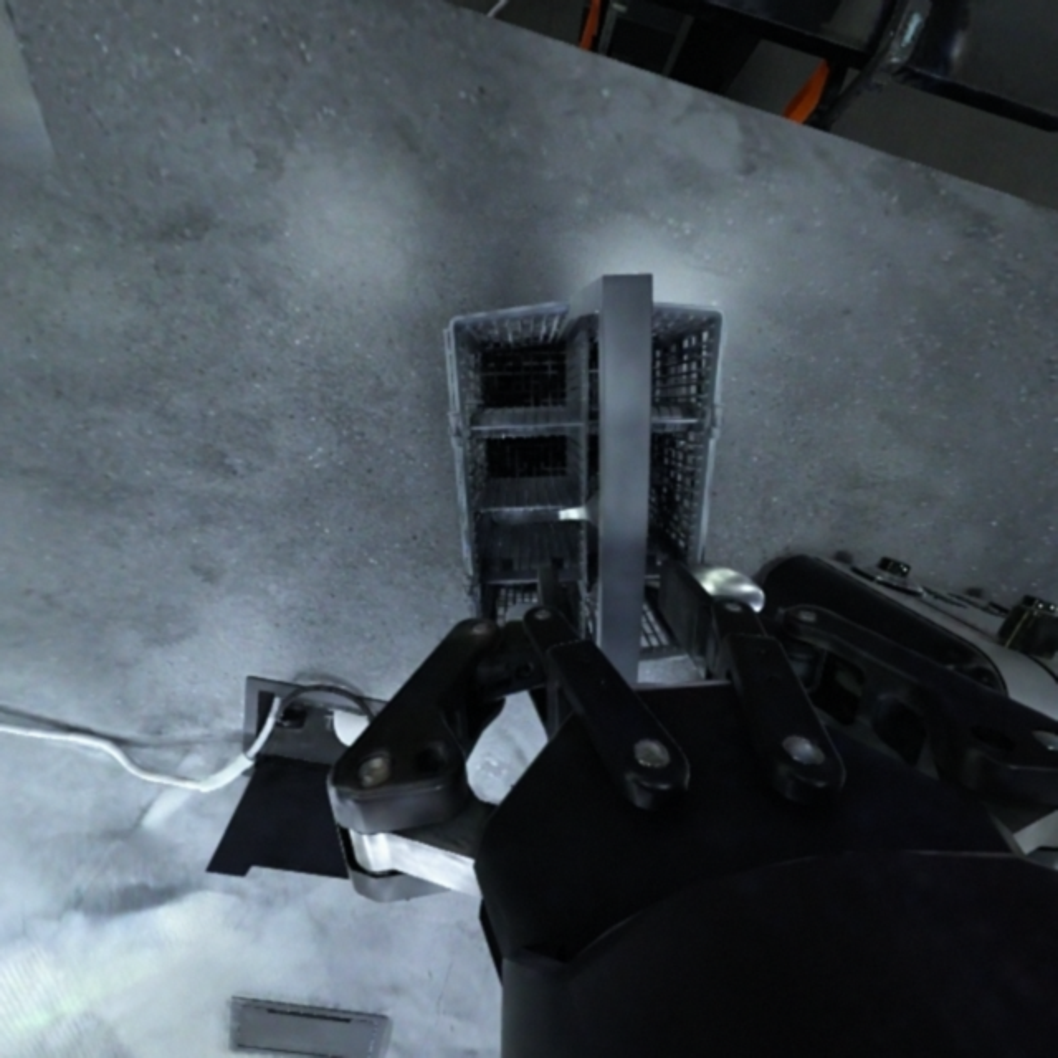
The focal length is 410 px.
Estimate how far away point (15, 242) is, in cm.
30.5
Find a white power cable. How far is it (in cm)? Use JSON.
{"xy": [205, 784], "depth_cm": 42.2}
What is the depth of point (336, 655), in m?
0.417
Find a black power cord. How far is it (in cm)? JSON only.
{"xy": [288, 714], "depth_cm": 45.2}
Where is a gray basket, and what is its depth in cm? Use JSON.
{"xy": [637, 349], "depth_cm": 13.7}
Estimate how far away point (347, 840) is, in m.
0.077
